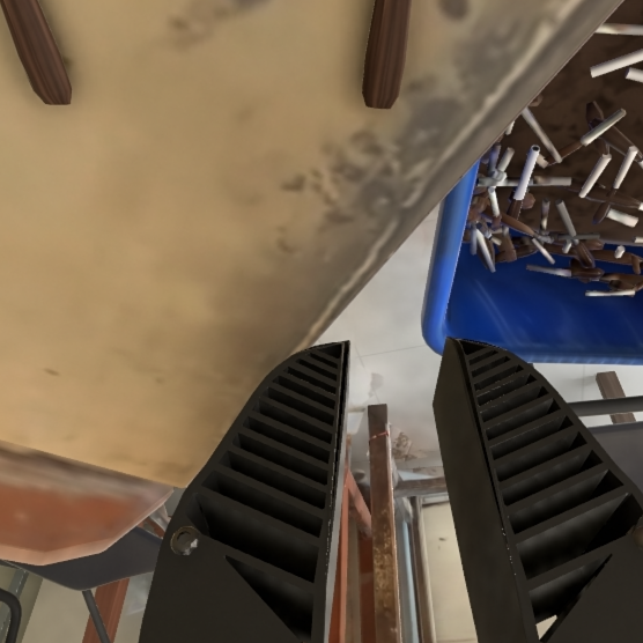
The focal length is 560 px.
viewer distance to the spot at pixel x=505, y=531:
3.1 inches
measured depth of the spot at pixel x=381, y=414:
66.2 inches
the spot at pixel x=598, y=93 vs the spot at pixel x=480, y=337 nearer camera:
The spot at pixel x=598, y=93
distance the spot at pixel x=192, y=103 to the spot at pixel x=598, y=93:
9.0 inches
